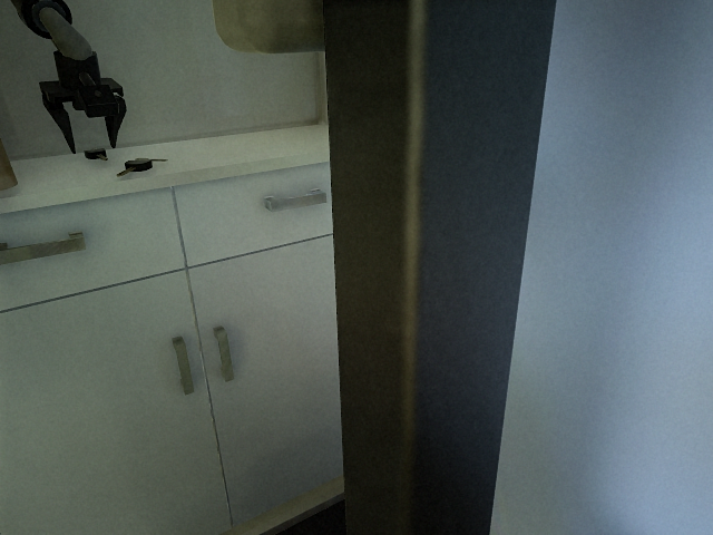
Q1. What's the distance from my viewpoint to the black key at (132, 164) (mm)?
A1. Approx. 724mm.

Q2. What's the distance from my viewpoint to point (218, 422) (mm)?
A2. Approx. 928mm.

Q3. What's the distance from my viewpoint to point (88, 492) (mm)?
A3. Approx. 840mm.

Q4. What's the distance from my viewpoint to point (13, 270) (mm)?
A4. Approx. 671mm.

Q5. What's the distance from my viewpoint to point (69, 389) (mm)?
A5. Approx. 764mm.

